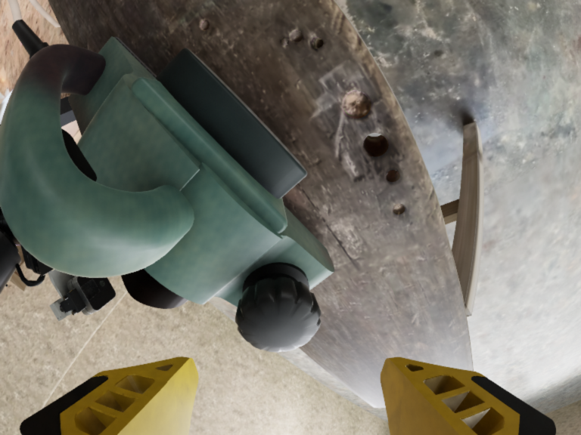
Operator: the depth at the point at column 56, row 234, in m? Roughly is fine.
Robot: Close to 0.06 metres.
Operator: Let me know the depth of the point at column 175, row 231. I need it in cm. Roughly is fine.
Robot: Depth: 11 centimetres.
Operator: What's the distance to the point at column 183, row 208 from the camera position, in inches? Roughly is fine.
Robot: 5 inches, roughly.
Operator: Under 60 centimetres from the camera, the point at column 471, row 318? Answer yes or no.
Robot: No.
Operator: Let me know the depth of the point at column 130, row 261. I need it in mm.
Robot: It's 92 millimetres away.
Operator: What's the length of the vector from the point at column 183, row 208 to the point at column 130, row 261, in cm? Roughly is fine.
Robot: About 4 centimetres.
